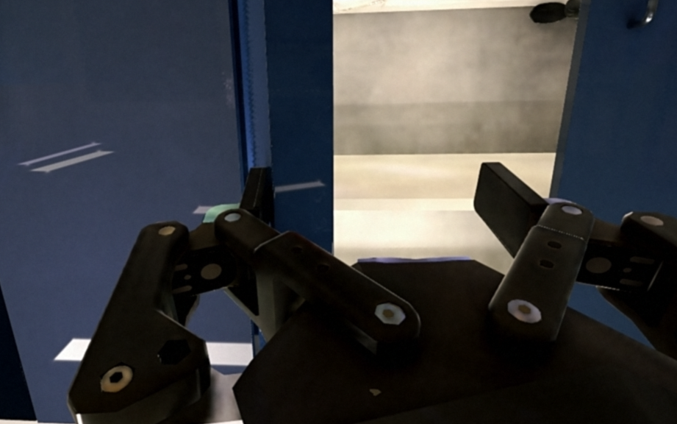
est. distance point column 278, row 115 to the blue cupboard door @ column 278, row 140 = 0.8 cm
depth to the blue cupboard door @ column 278, row 140 = 12.2 cm
point column 151, row 341 to point column 1, row 184 straight line = 68.9 cm
point column 149, row 163 depth (from camera) = 54.8 cm
point column 151, row 341 z-depth = 7.2 cm
depth at point column 1, row 184 = 54.8 cm
range to point column 124, row 122 = 52.6 cm
sensor-to-point column 124, row 306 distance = 8.0 cm
